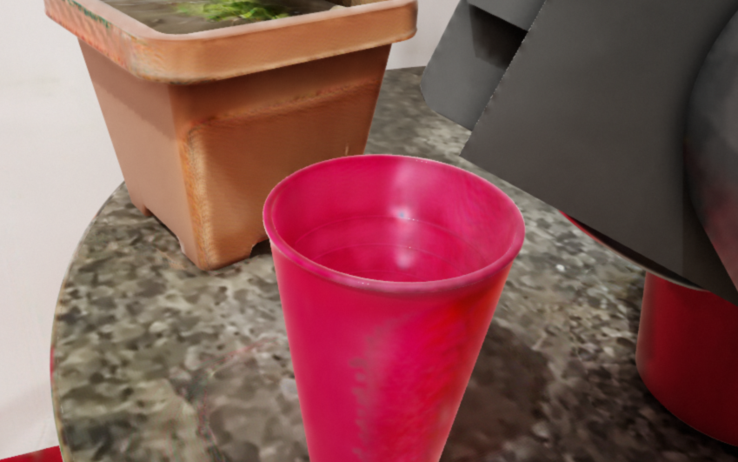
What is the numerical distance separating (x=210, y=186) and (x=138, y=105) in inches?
2.46

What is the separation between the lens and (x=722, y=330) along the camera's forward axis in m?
0.297

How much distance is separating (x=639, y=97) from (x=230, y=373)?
0.942 ft

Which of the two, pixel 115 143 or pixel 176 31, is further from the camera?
pixel 115 143

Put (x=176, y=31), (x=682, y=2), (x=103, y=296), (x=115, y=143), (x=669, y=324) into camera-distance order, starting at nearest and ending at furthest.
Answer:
1. (x=682, y=2)
2. (x=669, y=324)
3. (x=176, y=31)
4. (x=103, y=296)
5. (x=115, y=143)

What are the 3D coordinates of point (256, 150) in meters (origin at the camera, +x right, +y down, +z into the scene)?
(-0.064, -0.045, 0.391)

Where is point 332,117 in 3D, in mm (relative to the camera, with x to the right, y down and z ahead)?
(-22, -68, 416)

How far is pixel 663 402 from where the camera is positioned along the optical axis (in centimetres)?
34.3

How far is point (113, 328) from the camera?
1.226 feet

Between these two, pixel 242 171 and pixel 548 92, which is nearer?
pixel 548 92

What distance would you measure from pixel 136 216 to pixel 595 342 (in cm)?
30.6

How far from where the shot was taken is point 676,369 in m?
0.327

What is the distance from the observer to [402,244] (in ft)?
0.969

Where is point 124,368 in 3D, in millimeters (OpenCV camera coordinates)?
(-124, 70, 349)

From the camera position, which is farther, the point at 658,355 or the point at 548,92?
the point at 658,355

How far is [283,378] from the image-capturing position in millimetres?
350

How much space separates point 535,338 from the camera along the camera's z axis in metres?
0.388

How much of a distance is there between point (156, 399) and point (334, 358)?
13.9 centimetres

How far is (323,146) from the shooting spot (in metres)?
0.425

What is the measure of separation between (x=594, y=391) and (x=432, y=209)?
144 mm

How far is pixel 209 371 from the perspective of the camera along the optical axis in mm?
350

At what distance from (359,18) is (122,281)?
0.676 ft

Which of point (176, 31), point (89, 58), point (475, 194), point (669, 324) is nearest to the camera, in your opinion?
point (475, 194)
